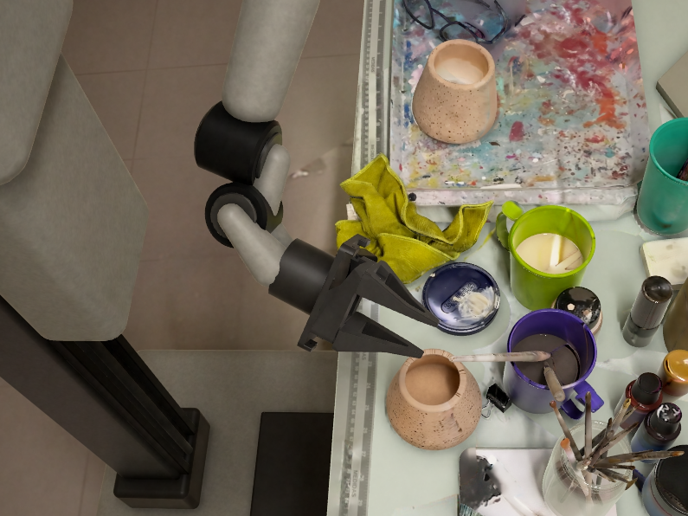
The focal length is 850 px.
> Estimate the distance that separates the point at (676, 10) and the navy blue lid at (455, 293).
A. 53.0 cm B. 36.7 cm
A
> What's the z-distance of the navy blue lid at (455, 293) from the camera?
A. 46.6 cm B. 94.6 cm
B
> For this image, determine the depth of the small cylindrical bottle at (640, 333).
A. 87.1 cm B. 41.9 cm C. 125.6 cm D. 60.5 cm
A
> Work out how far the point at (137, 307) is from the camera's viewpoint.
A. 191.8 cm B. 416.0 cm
A
